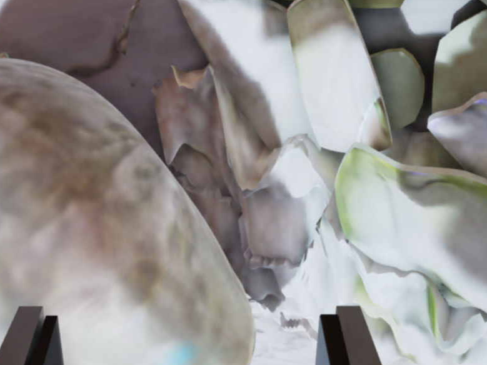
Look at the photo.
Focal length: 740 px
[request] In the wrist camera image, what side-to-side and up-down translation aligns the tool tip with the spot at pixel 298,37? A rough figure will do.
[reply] Roughly 2 centimeters right and 3 centimeters up.
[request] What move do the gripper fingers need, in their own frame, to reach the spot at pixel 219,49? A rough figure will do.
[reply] 1 centimeter right, 2 centimeters up and 9 centimeters forward.
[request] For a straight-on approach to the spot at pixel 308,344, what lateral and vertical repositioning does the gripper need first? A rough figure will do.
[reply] Move the gripper 4 centimeters right and 10 centimeters down.
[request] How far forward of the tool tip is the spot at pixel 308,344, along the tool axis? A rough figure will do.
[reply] Roughly 11 centimeters.
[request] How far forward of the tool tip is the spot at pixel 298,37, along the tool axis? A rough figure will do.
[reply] Approx. 7 centimeters.
